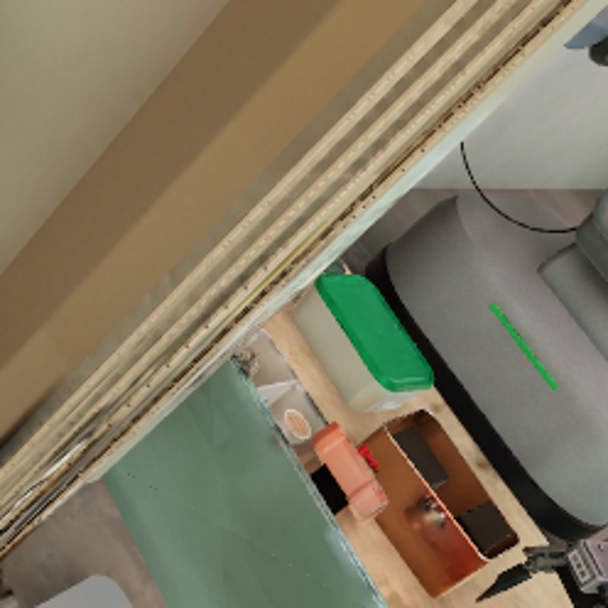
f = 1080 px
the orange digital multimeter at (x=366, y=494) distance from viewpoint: 100.1 cm.
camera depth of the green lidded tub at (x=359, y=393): 132.0 cm.
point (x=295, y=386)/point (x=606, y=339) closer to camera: Point (x=295, y=386).
